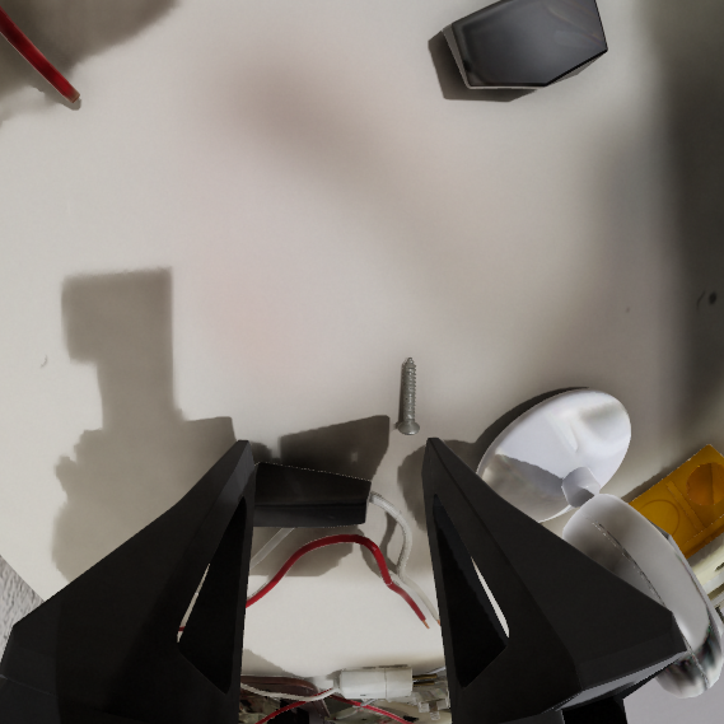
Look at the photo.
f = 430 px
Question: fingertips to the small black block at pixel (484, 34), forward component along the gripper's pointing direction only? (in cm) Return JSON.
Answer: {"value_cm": 1.7}

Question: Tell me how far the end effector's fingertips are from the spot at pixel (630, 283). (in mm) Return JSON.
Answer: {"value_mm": 102}

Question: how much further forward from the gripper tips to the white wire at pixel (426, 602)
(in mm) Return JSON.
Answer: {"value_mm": 9}

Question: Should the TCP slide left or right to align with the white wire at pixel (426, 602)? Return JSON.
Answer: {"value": "right"}

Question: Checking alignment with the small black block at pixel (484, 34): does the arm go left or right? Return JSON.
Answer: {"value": "right"}

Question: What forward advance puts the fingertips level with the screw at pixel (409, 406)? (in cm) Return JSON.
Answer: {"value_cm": 1.7}

